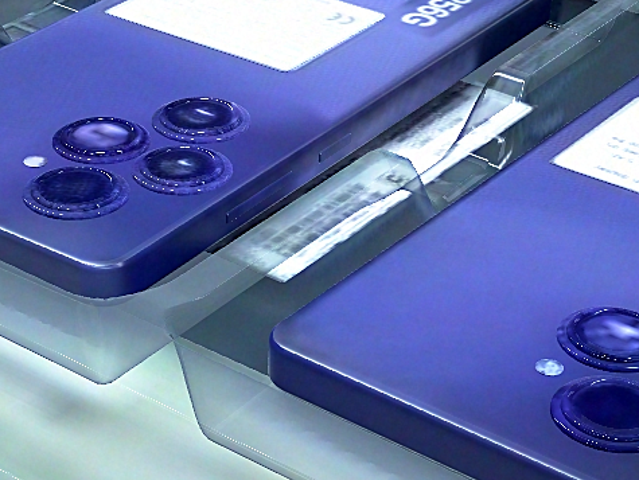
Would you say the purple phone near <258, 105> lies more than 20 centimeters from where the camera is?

Yes

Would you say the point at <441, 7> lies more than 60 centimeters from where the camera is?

No

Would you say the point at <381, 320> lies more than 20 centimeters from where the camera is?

Yes

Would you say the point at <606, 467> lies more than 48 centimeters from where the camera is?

No

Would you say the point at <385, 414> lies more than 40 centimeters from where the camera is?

No

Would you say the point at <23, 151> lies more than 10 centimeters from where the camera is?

Yes

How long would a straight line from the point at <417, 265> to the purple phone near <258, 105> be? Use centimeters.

~6.3 centimeters

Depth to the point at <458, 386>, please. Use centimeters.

~26.9 centimeters

